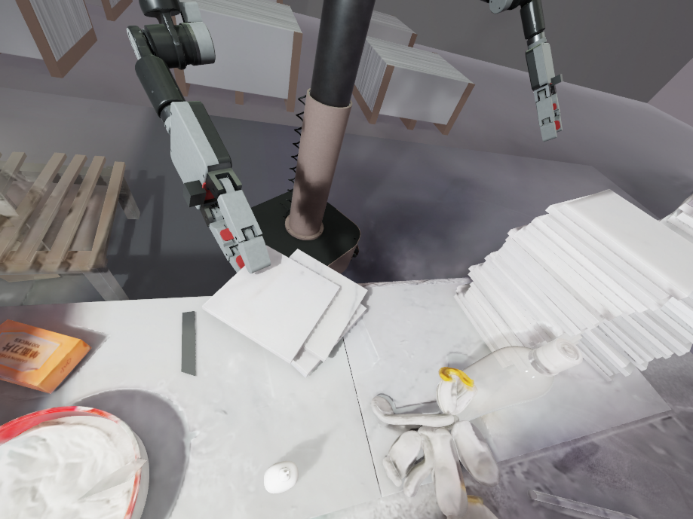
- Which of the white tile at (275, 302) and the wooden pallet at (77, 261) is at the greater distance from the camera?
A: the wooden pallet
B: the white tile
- A
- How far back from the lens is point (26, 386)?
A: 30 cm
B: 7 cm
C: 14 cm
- A
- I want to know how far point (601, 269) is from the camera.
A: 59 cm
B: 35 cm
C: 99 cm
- B
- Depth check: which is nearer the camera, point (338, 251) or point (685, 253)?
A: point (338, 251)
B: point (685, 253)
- B
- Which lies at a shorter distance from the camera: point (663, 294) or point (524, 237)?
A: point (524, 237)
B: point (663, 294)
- B
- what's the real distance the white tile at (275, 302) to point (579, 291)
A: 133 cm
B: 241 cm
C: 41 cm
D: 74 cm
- C
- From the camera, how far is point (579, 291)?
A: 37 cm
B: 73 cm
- A
